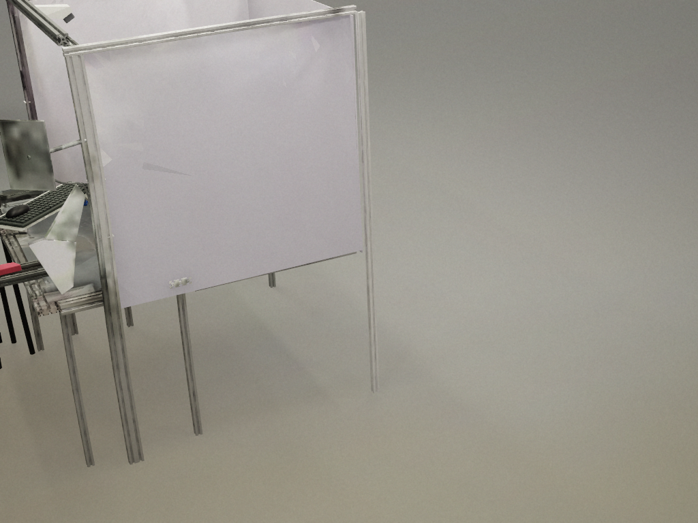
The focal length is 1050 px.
How far away does the point at (344, 13) sit from the point where this was shot?
Options: 2.51 m | 1.58 m | 3.98 m | 1.00 m
Answer:
3.98 m
What's the straight distance from the point at (44, 18) over to the point at (76, 403)?
Options: 2.25 m | 3.40 m | 1.49 m
Answer:
1.49 m
At what distance from the camera does the point at (37, 293) appear?
Options: 13.34 m | 4.02 m | 8.94 m | 6.00 m
Answer:
4.02 m
How far off is the point at (48, 188) from whoever took this picture?
Options: 10.26 m | 6.06 m | 3.57 m
Answer:
3.57 m
what is distance of the point at (44, 18) to the camera
Options: 3.86 m | 7.42 m | 2.01 m | 1.05 m
Answer:
3.86 m
What's the depth to the point at (76, 403)?
Options: 12.72 m | 7.25 m | 4.13 m
Answer:
4.13 m
what is distance of the point at (31, 12) to the camera
Options: 3.94 m | 2.11 m
Answer:
3.94 m
